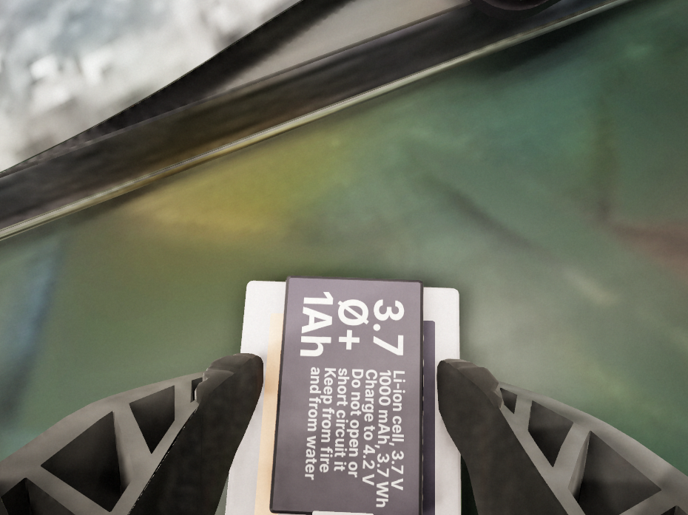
Prompt: How far away does the phone battery at pixel 345,408 sit from the point where this was shot?
Options: 23.5 cm | 47.3 cm | 11.7 cm
Response: 11.7 cm

Prompt: quick check: the surface at 235,258 or the surface at 219,441 closer to cam?
Options: the surface at 235,258 | the surface at 219,441
Response: the surface at 219,441

Prompt: What distance is there between the phone battery at pixel 345,408 and the surface at 390,366?
Response: 1.3 cm

Prompt: distance from the surface at 29,9 to the surface at 180,48?
Options: 2.9 cm | 4.3 cm
Response: 2.9 cm

Prompt: Distance of the surface at 390,366 from the lens?
Options: 6.1 cm | 11.9 cm
Response: 11.9 cm

Prompt: How far does the surface at 291,401 lie from the point of view of this shot?
Options: 7.9 cm | 11.7 cm
Response: 11.7 cm

Prompt: What's the distance to the surface at 29,9 from the camera position?
Options: 21.6 cm | 10.7 cm
Response: 10.7 cm

